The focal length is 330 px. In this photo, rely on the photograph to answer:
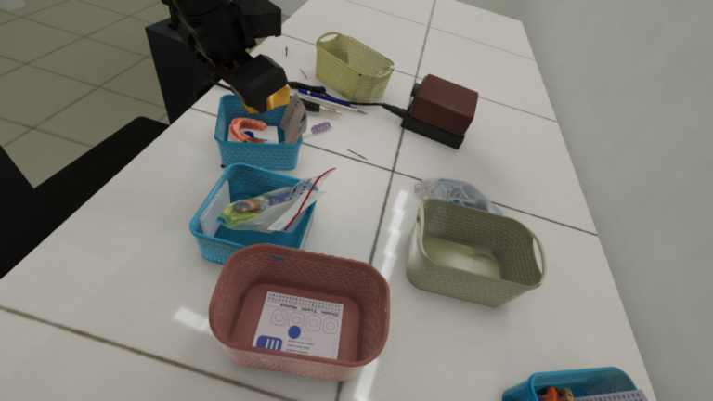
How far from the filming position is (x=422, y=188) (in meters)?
0.65

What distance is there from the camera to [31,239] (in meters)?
0.65

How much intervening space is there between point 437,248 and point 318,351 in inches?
10.54

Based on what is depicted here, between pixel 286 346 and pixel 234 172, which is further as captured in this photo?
pixel 234 172

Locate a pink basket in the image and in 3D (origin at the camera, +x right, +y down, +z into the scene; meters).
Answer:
(365, 314), at (0.012, 0.159, 0.459)

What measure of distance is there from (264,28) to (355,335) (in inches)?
16.59

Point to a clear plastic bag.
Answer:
(285, 211)

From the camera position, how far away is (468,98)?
30.20 inches

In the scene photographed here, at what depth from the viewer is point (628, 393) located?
1.339 feet

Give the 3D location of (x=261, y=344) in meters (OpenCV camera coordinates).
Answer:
(-0.119, 0.181, 0.413)

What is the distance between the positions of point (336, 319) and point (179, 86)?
2.812 feet

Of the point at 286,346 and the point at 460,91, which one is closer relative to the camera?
the point at 286,346

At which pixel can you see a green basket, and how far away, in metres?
[337,68], 0.787 metres

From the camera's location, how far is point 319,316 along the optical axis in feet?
1.48

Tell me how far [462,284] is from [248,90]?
387 millimetres

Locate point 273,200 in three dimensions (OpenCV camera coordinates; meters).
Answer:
(-0.127, 0.001, 0.504)

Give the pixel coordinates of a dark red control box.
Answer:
(432, 108)

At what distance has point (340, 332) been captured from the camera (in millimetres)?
445

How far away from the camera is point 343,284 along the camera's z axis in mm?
463

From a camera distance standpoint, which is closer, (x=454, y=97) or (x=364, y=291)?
(x=364, y=291)

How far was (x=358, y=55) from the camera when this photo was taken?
0.88 metres
